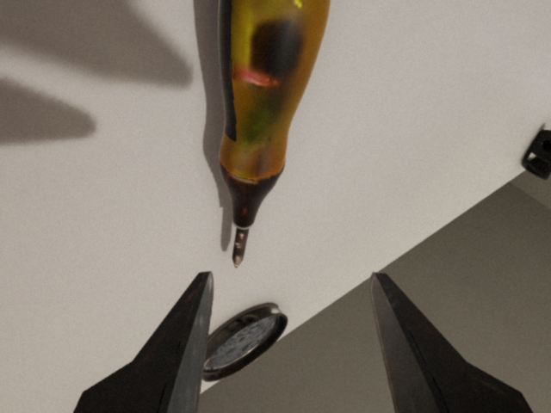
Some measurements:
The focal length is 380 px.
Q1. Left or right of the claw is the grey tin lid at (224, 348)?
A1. left

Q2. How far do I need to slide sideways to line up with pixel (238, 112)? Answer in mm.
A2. left: 14 millimeters

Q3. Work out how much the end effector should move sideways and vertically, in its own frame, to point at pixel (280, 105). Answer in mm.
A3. left: 2 millimeters and up: 28 millimeters

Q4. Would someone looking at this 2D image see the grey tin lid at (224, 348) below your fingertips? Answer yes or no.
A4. yes

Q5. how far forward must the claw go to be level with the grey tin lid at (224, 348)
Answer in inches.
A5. 4.2 inches

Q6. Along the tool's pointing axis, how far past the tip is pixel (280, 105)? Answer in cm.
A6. 3.9 centimeters

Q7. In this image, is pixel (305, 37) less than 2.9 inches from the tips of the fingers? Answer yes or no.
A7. yes

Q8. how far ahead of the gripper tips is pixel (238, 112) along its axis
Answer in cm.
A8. 4.1 centimeters

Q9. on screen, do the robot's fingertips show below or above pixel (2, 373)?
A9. above

